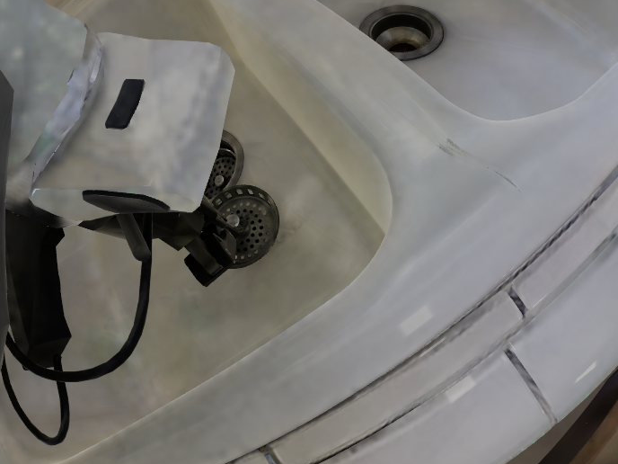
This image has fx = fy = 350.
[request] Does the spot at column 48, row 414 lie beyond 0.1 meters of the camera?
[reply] Yep.
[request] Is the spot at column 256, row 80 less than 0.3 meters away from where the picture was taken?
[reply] Nope.
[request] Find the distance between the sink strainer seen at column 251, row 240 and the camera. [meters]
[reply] Estimated at 0.331 meters.
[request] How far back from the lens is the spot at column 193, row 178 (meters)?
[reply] 0.110 meters or so.
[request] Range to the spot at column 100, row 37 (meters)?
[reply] I'd estimate 0.114 meters.
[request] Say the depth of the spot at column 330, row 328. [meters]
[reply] It's roughly 0.130 meters from the lens.
